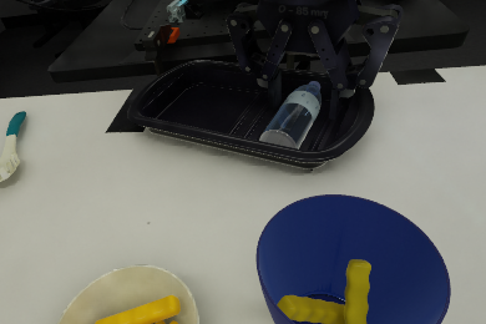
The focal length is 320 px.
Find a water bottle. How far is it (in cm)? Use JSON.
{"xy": [281, 128], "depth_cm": 28.6}
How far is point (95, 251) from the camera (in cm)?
26.6
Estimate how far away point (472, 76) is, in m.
0.37
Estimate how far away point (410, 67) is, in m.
1.90
